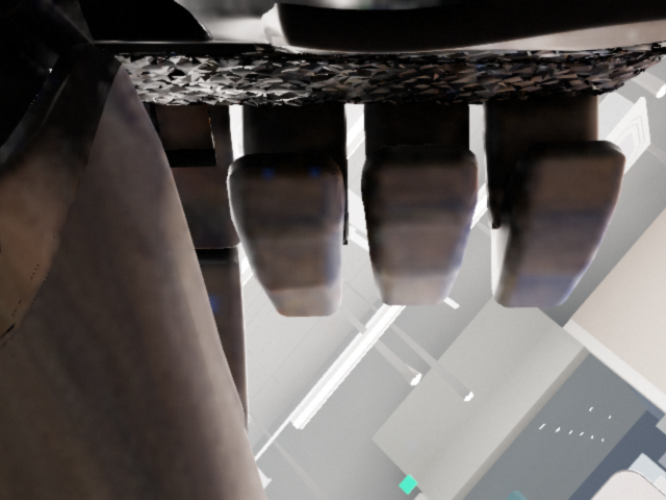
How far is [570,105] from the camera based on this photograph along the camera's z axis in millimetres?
117

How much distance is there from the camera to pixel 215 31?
77 millimetres

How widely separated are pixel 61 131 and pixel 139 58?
45 mm

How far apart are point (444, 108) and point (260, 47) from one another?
47mm

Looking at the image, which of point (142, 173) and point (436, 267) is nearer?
point (142, 173)

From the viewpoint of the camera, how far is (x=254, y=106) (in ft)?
0.41

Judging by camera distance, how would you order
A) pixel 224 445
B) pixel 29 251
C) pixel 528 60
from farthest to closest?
pixel 528 60 > pixel 224 445 > pixel 29 251

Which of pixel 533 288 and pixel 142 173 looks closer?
pixel 142 173

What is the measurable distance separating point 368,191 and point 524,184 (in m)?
0.02

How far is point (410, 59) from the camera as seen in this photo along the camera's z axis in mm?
84

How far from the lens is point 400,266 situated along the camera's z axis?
0.368ft

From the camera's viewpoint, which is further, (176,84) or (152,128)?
(176,84)

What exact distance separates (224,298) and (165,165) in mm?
96

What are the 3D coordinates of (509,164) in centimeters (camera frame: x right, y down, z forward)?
(2.7, -1.3, 11.8)

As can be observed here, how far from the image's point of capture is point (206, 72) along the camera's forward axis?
0.322 feet

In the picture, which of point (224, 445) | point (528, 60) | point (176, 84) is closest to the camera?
point (224, 445)

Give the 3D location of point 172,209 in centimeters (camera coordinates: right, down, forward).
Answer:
(-1.3, -0.3, 6.4)

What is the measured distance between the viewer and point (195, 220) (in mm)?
151

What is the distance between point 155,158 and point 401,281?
6.4 centimetres

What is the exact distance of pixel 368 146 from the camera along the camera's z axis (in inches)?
4.89

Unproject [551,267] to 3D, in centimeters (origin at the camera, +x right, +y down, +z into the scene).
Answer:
(3.4, 0.3, 11.8)

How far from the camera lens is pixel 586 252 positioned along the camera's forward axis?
0.11 metres

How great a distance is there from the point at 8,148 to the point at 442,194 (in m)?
0.06
